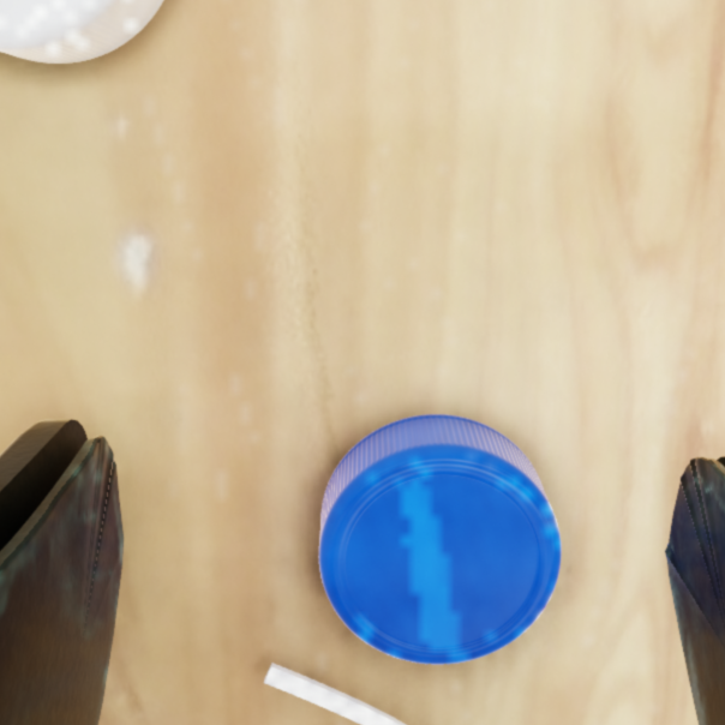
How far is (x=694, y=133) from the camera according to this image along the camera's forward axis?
9.7 cm

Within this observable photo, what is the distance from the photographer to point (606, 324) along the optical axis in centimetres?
10.4

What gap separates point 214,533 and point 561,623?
0.165 ft

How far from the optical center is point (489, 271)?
102mm

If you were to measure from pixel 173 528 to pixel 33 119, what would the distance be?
55mm

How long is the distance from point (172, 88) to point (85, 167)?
14 millimetres

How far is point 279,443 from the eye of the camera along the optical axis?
108mm

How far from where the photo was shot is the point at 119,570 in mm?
78

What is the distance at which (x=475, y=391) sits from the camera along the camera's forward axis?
0.348 feet

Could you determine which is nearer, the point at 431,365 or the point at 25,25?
the point at 25,25

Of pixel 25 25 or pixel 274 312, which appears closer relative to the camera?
pixel 25 25

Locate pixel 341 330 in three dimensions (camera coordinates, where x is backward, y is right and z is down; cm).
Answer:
(-10.4, -0.3, -0.4)

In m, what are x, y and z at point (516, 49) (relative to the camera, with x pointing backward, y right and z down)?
(-0.095, 0.018, -0.036)

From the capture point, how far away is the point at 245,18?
9.4 cm

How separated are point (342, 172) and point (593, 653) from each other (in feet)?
0.248

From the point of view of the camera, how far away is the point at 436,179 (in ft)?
0.325
